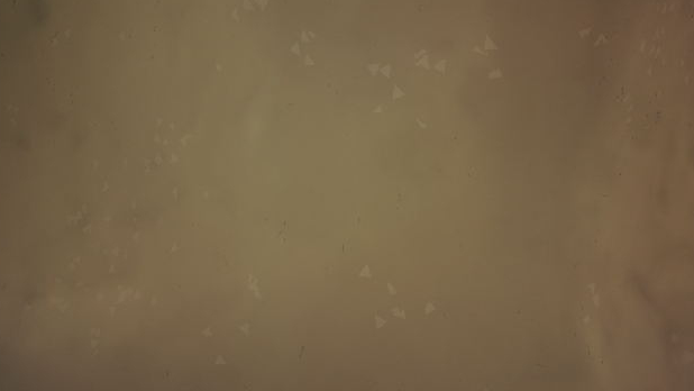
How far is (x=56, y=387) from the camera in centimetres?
6.2

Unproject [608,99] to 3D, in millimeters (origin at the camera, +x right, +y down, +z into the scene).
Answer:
(16, -6, 49)

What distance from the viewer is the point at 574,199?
4.9cm

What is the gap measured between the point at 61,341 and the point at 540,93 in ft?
0.138

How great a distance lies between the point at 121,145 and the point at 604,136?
38mm

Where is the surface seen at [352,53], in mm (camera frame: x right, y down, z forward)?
(0, -9, 51)

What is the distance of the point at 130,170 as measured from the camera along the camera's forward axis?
6.5 centimetres

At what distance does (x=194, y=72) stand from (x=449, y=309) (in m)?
0.026

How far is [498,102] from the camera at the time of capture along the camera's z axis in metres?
0.047

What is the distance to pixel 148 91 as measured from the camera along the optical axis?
2.51 inches

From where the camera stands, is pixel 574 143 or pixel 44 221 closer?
pixel 574 143

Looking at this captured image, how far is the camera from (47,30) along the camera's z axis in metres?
0.071

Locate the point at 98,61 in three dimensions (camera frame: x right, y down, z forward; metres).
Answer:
(-0.021, -0.011, 0.067)

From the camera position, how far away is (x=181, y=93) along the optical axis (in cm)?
6.1

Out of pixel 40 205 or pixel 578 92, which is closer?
pixel 578 92

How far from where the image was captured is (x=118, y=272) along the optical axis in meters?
0.064

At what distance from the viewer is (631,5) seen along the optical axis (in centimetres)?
4.7

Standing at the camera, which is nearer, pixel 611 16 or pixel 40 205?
pixel 611 16
